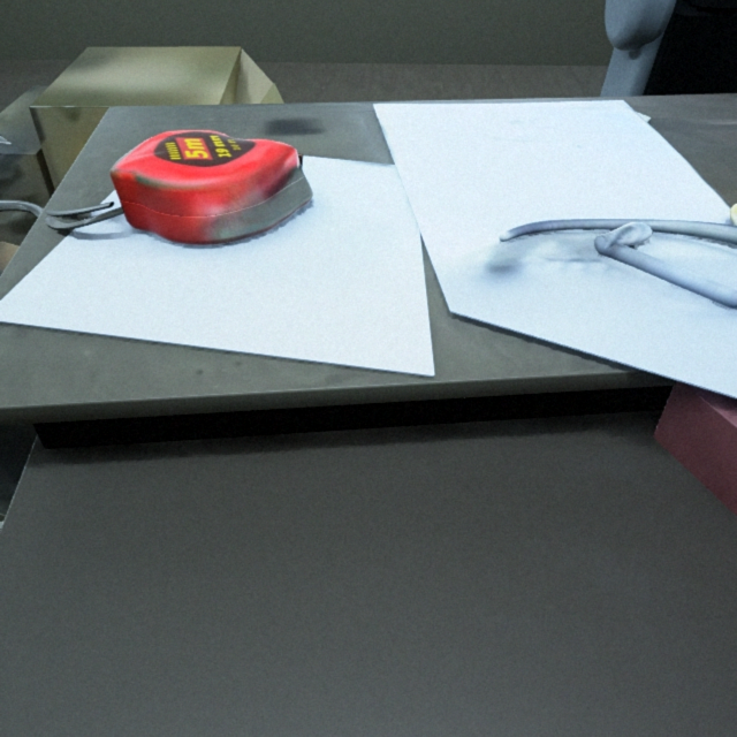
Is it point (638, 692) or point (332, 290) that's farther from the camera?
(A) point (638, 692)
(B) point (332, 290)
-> (B)
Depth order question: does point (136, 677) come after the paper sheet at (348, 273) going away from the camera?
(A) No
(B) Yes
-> (A)
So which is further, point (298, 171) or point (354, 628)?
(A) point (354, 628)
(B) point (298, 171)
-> (B)
